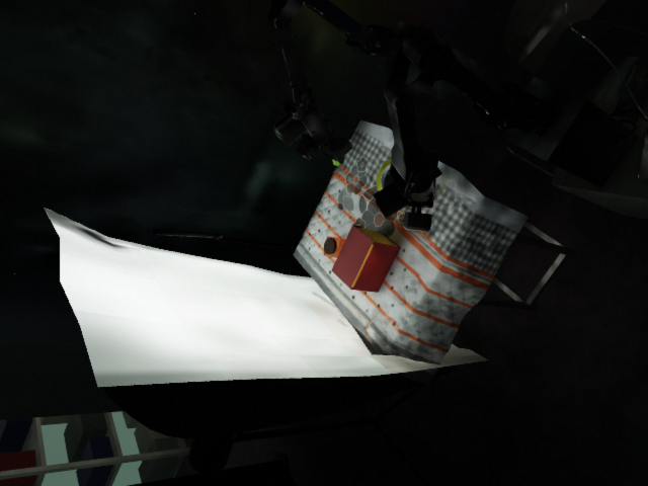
Question: Which is farther from the spot the photo was taken from, the box at <375, 259> or the spot at pixel <331, 277>?
1: the box at <375, 259> 2: the spot at pixel <331, 277>
Answer: 2

Question: Compute the depth of the spot at pixel <525, 237> in camera coordinates.
1: 0.43 m 2: 0.81 m 3: 0.23 m 4: 1.54 m
Answer: 4

Question: Compute the depth of the spot at pixel <423, 375> in camera coordinates.
1: 2.92 m 2: 1.37 m 3: 6.24 m
Answer: 2

Question: Say the depth of the spot at pixel <396, 47>.
1: 1.40 m 2: 2.45 m
Answer: 1

